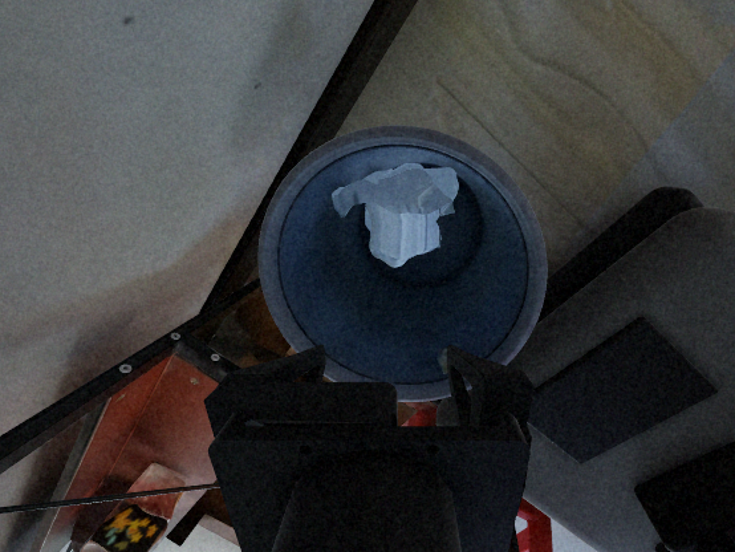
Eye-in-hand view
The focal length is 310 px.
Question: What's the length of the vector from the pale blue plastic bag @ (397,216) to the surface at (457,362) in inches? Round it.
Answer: 13 inches

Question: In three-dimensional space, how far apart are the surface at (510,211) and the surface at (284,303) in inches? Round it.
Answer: 9 inches

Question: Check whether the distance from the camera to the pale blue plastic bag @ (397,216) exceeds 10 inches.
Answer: Yep

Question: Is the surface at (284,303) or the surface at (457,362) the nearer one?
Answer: The surface at (457,362)

